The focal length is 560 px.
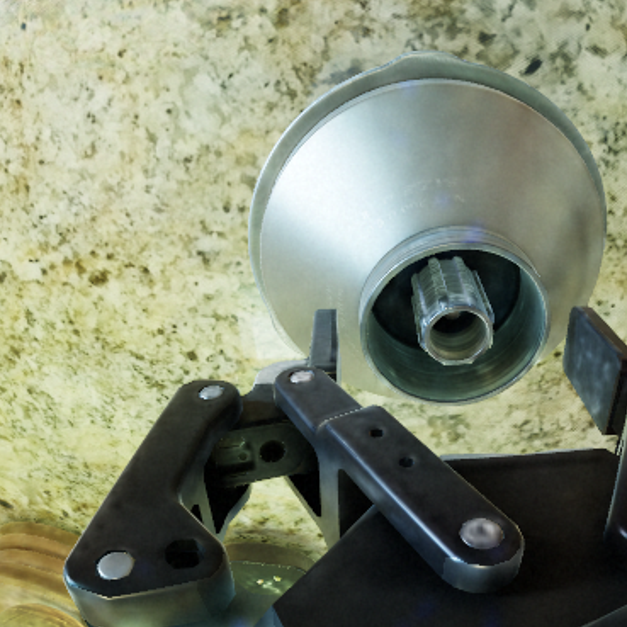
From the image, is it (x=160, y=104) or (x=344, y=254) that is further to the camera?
(x=160, y=104)

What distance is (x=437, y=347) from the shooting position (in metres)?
0.159

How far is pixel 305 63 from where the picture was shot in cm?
26.9

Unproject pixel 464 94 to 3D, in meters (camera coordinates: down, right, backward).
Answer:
(-0.068, 0.046, -0.158)

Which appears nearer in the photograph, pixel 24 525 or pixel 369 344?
pixel 369 344

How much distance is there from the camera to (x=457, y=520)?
0.225 feet

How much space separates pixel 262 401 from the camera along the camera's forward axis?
11.8cm

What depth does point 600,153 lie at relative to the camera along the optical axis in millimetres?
279

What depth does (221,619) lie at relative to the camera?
0.228ft

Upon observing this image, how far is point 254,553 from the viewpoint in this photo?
1.485 feet

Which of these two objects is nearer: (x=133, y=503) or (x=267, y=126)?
(x=133, y=503)

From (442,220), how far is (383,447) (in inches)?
3.28

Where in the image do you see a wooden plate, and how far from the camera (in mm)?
[43,546], 462 mm

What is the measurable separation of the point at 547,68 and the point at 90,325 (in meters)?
0.326

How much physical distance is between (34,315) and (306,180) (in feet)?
0.908

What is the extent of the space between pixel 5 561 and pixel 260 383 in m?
0.483

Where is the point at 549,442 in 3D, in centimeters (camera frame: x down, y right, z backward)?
(10.0, 18.0, -39.3)

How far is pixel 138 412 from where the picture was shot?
0.401 meters
